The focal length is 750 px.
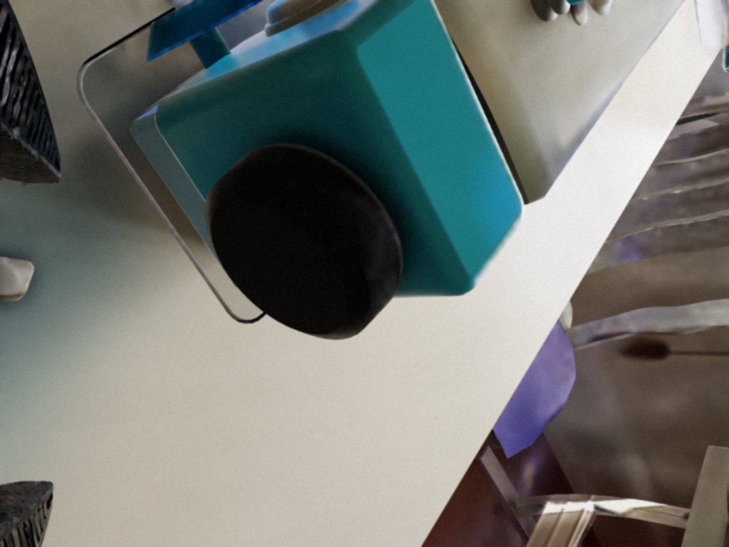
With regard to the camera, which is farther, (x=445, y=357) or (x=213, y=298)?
(x=445, y=357)

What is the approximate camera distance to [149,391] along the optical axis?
42.5 cm

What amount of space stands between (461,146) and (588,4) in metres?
0.124

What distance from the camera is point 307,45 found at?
24.6 centimetres

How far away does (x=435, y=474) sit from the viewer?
23.55 inches

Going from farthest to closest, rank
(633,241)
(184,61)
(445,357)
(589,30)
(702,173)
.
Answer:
(633,241)
(702,173)
(445,357)
(184,61)
(589,30)

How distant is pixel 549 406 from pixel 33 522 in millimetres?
1240

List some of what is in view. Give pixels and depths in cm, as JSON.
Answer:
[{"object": "chair", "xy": [656, 323], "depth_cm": 137.6}]

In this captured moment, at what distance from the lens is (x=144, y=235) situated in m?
0.427

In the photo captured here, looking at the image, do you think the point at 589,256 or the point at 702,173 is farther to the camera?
the point at 702,173

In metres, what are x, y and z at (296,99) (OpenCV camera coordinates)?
(-0.023, -0.059, 0.255)

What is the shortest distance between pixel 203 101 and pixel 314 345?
25.6cm

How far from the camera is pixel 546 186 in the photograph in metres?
0.313

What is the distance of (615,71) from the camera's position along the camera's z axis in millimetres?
364

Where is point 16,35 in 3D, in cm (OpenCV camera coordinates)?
(-7.1, -4.8, 15.3)

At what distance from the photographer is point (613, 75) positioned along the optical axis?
36.2 cm

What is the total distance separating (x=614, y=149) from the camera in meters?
0.846
